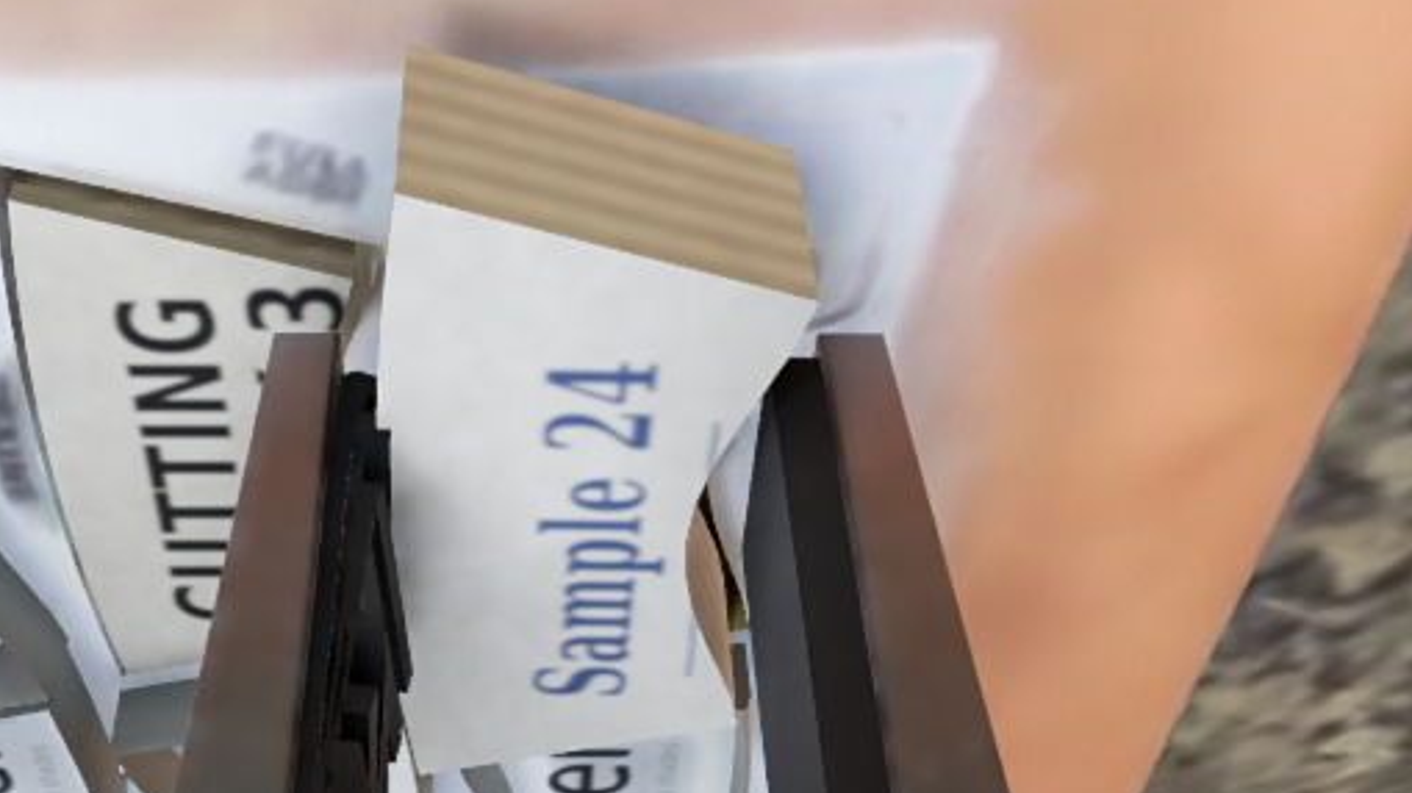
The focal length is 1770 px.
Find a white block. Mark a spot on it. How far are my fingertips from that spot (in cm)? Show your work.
Where the fingertips would meet: pixel (575, 452), depth ≈ 11.0 cm
White block: pixel (528, 428), depth ≈ 9.8 cm
Forward = object depth - fingertip depth = 9.8 - 11.0 = -1.2 cm
Right of the fingertips ≈ -0.3 cm
Down from the fingertips ≈ -0.3 cm
Distance = √(forward² + right² + down²) = √((-1.2)² + (-0.3)² + (-0.3)²) = 1.3 cm
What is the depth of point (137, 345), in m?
0.12
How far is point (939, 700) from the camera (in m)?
0.09
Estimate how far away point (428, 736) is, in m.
0.12
